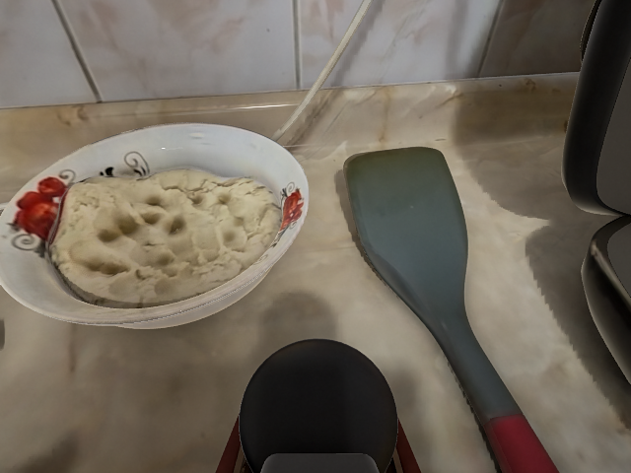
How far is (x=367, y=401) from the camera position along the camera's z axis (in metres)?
0.115

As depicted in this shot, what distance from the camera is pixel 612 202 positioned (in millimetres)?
238

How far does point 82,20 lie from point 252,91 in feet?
0.515

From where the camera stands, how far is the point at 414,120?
407 mm

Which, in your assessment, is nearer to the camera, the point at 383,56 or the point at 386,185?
the point at 386,185

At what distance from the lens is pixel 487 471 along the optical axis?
0.194 m

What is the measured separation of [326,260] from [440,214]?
0.099 meters

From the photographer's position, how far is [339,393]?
11.6 cm

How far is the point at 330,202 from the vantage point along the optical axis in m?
0.347

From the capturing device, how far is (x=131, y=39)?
33.0 centimetres

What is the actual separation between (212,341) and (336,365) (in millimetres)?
149

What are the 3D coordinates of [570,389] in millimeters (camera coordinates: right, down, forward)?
(160, 96, 225)

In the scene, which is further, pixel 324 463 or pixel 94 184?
pixel 94 184

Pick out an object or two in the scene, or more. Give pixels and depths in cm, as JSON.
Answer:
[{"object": "spatula", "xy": [400, 181], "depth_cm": 29.7}, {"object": "white cord", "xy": [360, 16], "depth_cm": 24.6}, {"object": "white bowl", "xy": [161, 150], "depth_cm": 31.8}]

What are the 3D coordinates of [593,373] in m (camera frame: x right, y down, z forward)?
(0.179, 0.089, 0.232)

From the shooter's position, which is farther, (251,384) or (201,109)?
(201,109)

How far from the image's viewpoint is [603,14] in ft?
0.640

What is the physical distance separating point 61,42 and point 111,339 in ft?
0.895
